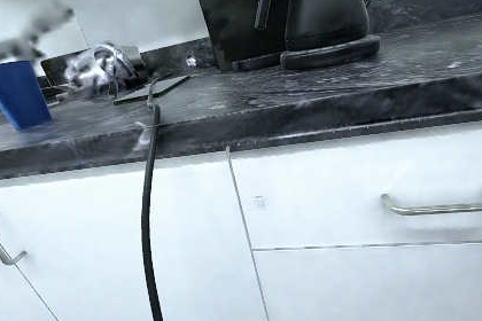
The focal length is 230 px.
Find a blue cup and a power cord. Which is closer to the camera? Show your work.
Blue cup: at (21, 91), depth ~ 41.6 cm
Power cord: at (147, 190), depth ~ 23.4 cm
Depths: 23.4 < 41.6
Answer: power cord
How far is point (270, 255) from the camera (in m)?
0.335
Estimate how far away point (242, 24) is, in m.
0.537
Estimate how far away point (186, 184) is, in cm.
30.6
